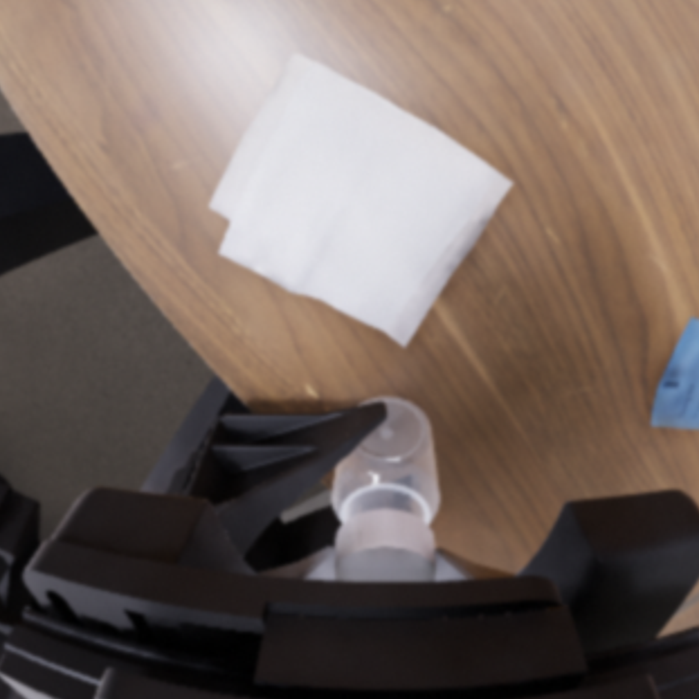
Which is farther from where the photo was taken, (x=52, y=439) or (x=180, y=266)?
(x=52, y=439)

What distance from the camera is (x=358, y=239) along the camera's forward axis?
0.608 ft

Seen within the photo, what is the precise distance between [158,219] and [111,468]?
1.551 meters

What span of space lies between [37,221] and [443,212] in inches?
22.08

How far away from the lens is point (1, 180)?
1.346ft

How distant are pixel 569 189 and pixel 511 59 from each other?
0.062 m

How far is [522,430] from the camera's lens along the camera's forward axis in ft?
0.731

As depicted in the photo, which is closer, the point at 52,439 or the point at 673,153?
the point at 673,153

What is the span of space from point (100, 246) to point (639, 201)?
126.4 centimetres

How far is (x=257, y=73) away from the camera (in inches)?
6.34

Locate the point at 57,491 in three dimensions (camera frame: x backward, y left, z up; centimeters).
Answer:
(-153.8, 122.7, -57.3)

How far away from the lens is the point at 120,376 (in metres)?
1.268

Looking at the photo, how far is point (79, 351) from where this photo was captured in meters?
1.245

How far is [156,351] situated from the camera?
1221mm

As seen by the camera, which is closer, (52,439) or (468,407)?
(468,407)

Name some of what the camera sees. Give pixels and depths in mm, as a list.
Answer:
- white tissue (345, 201): 178 mm

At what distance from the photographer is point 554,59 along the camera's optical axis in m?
0.147

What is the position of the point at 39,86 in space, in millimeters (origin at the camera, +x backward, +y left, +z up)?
(-163, 160, 132)
